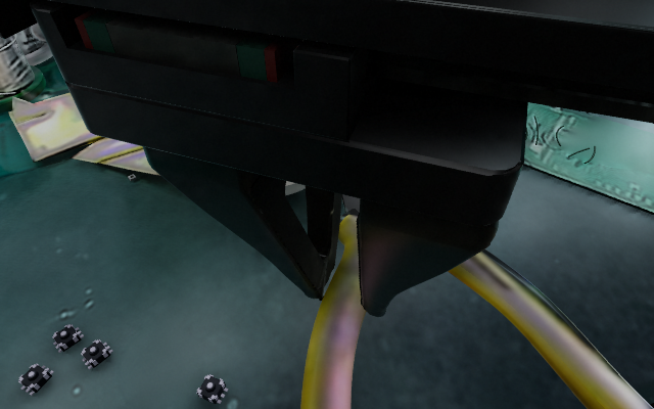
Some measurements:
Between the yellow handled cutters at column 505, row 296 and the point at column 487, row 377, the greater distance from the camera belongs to the point at column 487, row 377.
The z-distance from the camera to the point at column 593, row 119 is 29.3 centimetres.
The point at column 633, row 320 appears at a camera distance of 19.0 centimetres.
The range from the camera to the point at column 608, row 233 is 22.5 centimetres.
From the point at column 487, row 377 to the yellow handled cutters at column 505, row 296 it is 6.2 centimetres.
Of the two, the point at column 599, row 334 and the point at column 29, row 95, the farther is the point at column 29, row 95.
